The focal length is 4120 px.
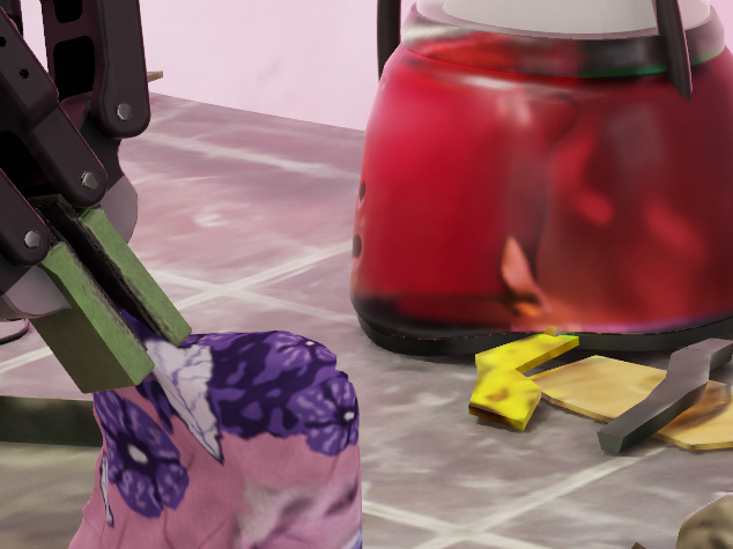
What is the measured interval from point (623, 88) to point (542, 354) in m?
0.093

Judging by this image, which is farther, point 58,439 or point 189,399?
point 58,439

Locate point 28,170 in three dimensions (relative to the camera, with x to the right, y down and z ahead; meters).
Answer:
(-0.079, -0.024, 0.961)

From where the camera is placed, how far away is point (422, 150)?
1389mm

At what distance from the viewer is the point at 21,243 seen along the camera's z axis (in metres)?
0.935

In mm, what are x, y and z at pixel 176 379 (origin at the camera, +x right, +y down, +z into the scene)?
(-44, 24, 955)

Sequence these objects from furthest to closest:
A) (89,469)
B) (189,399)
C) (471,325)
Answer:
(471,325), (89,469), (189,399)

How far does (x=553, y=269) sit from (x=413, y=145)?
2.61 inches

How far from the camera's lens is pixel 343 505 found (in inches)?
37.87

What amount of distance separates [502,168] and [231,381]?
1.398 feet

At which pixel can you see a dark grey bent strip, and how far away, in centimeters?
(673, 399), 130.7 centimeters

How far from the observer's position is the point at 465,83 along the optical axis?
1.382 meters

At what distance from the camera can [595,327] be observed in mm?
1376

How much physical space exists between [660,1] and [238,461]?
455 mm

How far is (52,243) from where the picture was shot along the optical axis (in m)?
0.944

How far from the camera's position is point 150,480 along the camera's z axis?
988 mm

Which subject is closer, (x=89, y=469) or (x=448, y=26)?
(x=89, y=469)

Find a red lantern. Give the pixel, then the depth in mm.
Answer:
[487, 229], 1375 mm

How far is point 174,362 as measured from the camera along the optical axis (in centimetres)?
95.7
